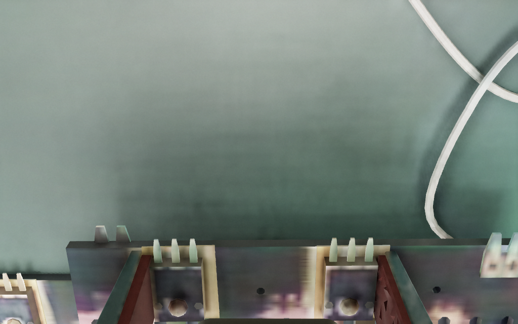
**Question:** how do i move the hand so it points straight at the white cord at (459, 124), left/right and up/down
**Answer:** Right: 6.3 cm, up: 4.5 cm

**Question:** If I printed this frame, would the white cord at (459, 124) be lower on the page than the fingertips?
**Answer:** No

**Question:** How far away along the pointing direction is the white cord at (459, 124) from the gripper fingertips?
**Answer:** 2.2 cm

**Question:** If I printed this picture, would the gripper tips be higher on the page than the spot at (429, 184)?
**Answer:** No

